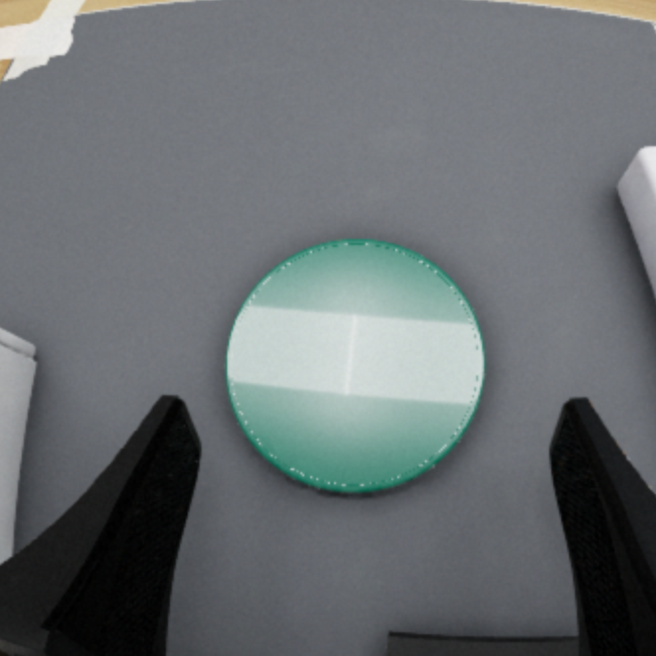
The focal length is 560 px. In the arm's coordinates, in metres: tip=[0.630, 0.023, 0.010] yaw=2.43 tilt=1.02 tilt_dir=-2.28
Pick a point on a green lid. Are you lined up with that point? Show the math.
Green lid: at (328, 374)
Spot straight below the gripper: (378, 440)
Gap right in the picture ≈ -0.016 m
Gap up in the picture ≈ 0.022 m
Picture right, in the arm's axes = (cos(yaw), sin(yaw)) = (cos(2.43), sin(2.43)) = (-0.757, 0.653)
Picture up, in the arm's axes = (-sin(yaw), cos(yaw)) = (-0.653, -0.757)
Move = gap right * picture right + gap up * picture up = -0.016 * (-0.757, 0.653) + 0.022 * (-0.653, -0.757) = (-0.002, -0.027) m
New position = tip + move = (0.630, 0.023) + (-0.002, -0.027) = (0.628, -0.004) m
Length of the move = sqrt((-0.002)^2 + (-0.027)^2) = 0.027 m
Lined up (within 0.02 m)? 0.027 >= 0.02, so no
